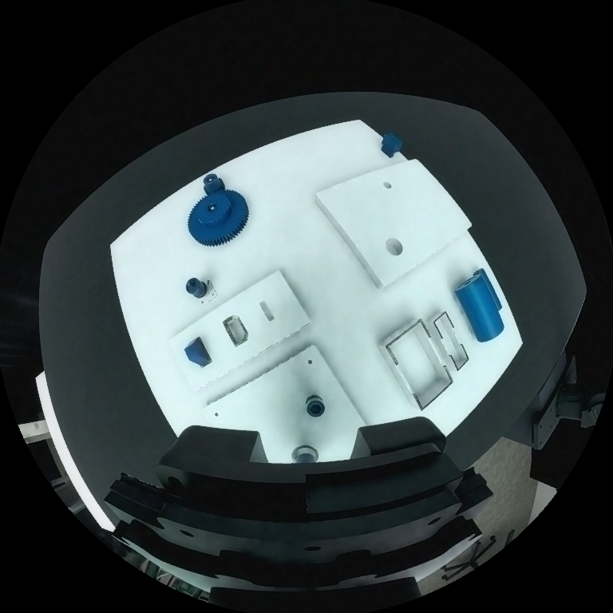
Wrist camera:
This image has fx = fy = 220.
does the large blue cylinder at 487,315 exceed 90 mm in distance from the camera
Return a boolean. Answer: True
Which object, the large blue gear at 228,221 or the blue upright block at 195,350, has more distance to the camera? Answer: large blue gear
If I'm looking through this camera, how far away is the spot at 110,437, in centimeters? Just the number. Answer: 15.0
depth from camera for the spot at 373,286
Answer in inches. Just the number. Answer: 7.1
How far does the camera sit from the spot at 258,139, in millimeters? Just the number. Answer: 220
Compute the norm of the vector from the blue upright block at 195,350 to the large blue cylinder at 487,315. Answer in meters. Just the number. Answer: 0.249
